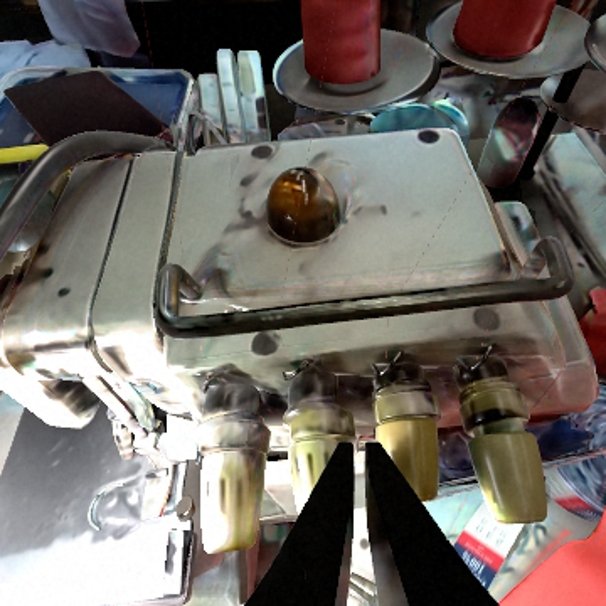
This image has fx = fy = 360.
Query: Looking at the image, is the point at <297, 347> situated on the gripper's left or right?
Result: Left.
Query: Tell me how much farther the gripper must advance to line up with the point at <297, 347>. Measure in centimeters.
Result: Approx. 2.4 cm.
Query: Check whether the point at <374, 154> sits less than 4.7 cm away from the jaw tips.
Result: No.
